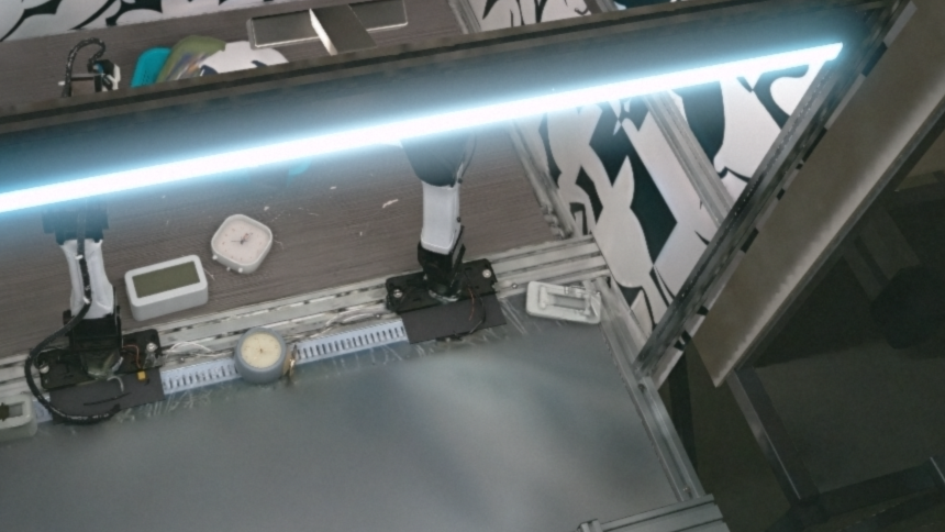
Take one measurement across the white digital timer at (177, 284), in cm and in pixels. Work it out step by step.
Real size ≈ 13.4 cm
Edges: (128, 297), (205, 277)
Apparent size = √((205 - 128)² + (297 - 277)²) = 80 px
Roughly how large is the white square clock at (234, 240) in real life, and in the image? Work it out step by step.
Real size ≈ 9.9 cm
Edges: (218, 229), (263, 259)
Apparent size = √((263 - 218)² + (259 - 229)²) = 54 px
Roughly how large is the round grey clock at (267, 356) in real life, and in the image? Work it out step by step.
Real size ≈ 10.2 cm
Edges: (234, 356), (295, 356)
Apparent size = 295 - 234 = 61 px
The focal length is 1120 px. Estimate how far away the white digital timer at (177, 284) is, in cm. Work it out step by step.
Distance from the camera = focal length × real size / apparent size = 1120 × 13.4 / 80 = 187.6 cm
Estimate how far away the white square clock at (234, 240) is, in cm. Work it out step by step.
Distance from the camera = focal length × real size / apparent size = 1120 × 9.9 / 54 = 205.3 cm
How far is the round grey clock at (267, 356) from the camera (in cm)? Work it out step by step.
Distance from the camera = focal length × real size / apparent size = 1120 × 10.2 / 61 = 187.3 cm
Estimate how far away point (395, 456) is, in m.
1.827
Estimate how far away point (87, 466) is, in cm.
177.1
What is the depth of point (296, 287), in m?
2.004
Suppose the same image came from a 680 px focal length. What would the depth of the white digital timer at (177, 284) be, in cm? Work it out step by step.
Distance from the camera = focal length × real size / apparent size = 680 × 13.4 / 80 = 113.9 cm
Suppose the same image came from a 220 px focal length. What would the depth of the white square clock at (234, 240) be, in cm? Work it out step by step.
Distance from the camera = focal length × real size / apparent size = 220 × 9.9 / 54 = 40.3 cm
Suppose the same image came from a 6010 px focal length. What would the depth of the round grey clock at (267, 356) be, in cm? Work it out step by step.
Distance from the camera = focal length × real size / apparent size = 6010 × 10.2 / 61 = 1005.0 cm
